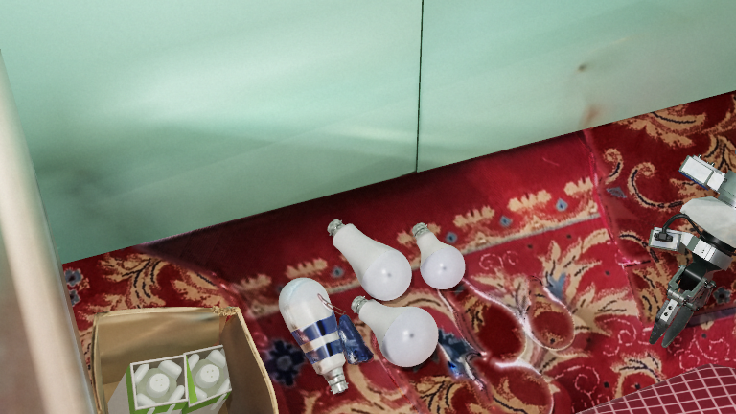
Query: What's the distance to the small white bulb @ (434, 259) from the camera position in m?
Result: Approx. 3.53 m.
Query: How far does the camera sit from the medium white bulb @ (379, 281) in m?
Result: Approx. 3.52 m.
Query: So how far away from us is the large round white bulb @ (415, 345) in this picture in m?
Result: Approx. 3.47 m.
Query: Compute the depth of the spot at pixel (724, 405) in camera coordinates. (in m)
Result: Approx. 3.37 m.
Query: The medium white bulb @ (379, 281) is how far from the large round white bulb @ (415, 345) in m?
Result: Approx. 0.10 m.
